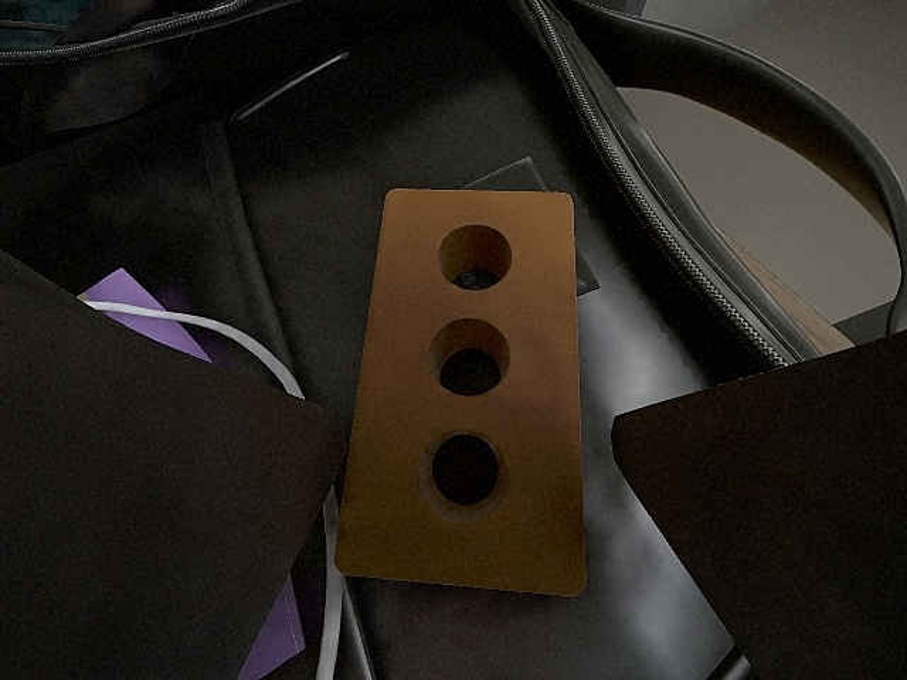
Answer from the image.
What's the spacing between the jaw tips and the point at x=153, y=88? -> ~19.0 cm.
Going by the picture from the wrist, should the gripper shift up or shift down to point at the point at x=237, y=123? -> Up.
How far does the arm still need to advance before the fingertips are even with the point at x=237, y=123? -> ~11.1 cm.
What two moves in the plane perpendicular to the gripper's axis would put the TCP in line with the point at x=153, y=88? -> Left: 13.1 cm; up: 10.1 cm.
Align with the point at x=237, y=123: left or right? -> Left.
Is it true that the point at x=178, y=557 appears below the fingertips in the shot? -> Yes.
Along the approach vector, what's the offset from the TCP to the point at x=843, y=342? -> ~8.1 cm.
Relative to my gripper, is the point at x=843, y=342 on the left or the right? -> Right.
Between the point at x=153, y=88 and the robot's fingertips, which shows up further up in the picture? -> The point at x=153, y=88.
